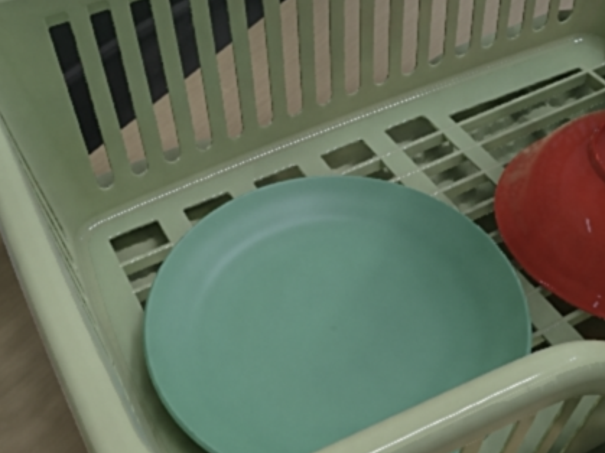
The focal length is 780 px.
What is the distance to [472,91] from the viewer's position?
509mm

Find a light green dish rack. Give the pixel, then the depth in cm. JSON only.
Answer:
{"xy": [109, 230], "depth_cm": 43.6}

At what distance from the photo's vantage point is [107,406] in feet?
0.650

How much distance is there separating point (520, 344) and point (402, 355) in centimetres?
5.4

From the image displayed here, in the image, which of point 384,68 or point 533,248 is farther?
point 384,68

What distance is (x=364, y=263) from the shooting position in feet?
1.339

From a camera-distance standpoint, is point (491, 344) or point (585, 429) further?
point (491, 344)

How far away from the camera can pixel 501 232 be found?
1.382ft

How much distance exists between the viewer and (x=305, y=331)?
0.380 metres

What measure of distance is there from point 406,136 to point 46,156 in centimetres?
23.1

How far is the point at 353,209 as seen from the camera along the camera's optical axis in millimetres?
425

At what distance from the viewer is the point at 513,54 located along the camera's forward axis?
52.7 cm

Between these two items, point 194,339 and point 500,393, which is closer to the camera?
point 500,393

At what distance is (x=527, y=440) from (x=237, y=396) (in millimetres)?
129

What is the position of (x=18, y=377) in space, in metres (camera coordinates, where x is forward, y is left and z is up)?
(0.430, 0.158, -0.084)

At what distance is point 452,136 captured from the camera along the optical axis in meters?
0.480

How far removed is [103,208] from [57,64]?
93 millimetres

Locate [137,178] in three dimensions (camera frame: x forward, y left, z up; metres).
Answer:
(0.439, 0.093, 0.027)
